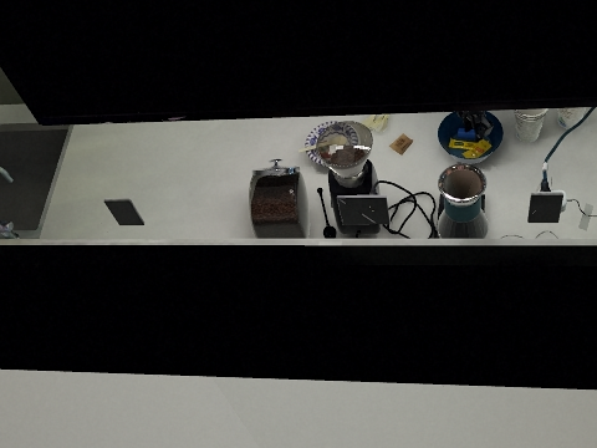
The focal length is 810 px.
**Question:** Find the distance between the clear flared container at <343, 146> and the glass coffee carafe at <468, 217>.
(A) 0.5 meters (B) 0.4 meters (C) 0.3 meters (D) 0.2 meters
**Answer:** B

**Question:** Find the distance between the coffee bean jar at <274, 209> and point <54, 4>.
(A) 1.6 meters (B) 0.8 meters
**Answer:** B

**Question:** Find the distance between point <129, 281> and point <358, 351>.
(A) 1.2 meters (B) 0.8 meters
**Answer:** B

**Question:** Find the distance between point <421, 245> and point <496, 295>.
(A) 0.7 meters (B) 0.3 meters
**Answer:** B

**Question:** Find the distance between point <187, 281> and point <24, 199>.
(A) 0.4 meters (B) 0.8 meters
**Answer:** B

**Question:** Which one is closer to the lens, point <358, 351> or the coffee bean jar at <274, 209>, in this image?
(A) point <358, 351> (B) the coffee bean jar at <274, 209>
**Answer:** B

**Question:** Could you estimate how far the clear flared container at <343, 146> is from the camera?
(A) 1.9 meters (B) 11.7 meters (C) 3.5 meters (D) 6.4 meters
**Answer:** A

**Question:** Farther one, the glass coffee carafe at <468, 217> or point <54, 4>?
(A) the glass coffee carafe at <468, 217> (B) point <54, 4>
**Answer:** A

